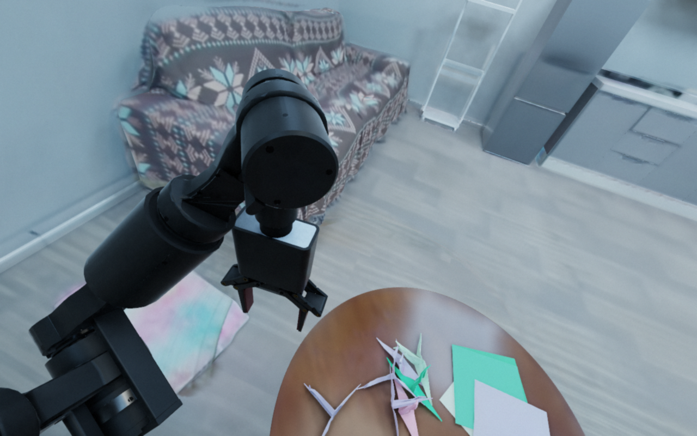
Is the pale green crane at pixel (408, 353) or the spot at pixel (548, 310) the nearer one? The pale green crane at pixel (408, 353).
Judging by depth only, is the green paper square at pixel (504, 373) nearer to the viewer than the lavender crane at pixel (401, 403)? Nope.
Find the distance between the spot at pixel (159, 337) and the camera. Around 105.4 cm.
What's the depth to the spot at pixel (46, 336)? Around 27.8 cm.
